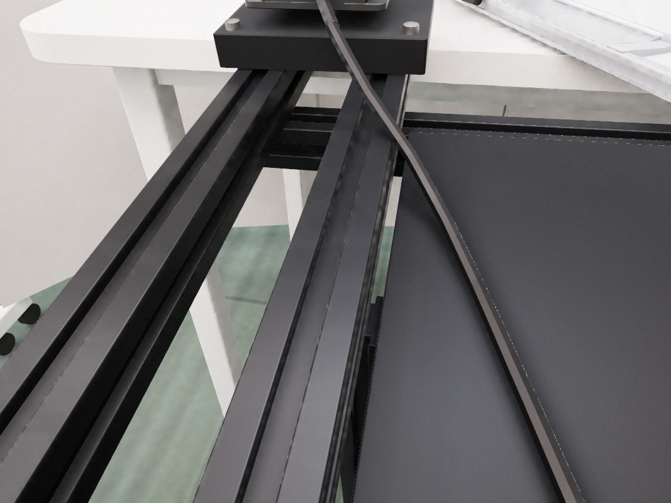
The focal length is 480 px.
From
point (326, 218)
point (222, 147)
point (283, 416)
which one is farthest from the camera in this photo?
point (222, 147)

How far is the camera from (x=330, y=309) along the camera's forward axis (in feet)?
0.505

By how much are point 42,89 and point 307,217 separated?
37.45 inches

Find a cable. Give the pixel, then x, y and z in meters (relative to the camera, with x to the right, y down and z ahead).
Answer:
(486,310), at (0.054, 0.021, 0.172)

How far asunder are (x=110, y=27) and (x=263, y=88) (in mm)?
209

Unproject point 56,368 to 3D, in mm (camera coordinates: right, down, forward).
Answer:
(-85, 36, 149)

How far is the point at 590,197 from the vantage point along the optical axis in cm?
22.6

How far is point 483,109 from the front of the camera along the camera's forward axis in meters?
1.025

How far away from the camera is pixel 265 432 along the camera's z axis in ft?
0.427

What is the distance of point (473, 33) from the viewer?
1.208ft

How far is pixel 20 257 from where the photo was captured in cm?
103.7

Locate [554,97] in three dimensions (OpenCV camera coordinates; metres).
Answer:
(0.187, -0.132, 0.410)

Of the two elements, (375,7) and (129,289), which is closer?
(129,289)

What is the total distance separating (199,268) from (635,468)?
0.165 meters

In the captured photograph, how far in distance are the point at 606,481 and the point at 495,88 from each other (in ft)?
1.157

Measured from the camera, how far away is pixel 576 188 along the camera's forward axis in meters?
0.231

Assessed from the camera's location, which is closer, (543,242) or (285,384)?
(285,384)

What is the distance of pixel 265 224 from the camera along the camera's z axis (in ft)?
4.160
